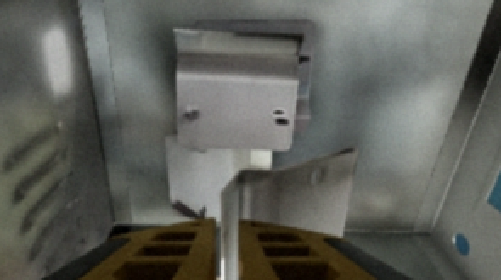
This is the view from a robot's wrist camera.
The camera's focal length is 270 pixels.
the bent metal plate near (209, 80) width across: 60 millimetres
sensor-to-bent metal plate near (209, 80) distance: 136 millimetres
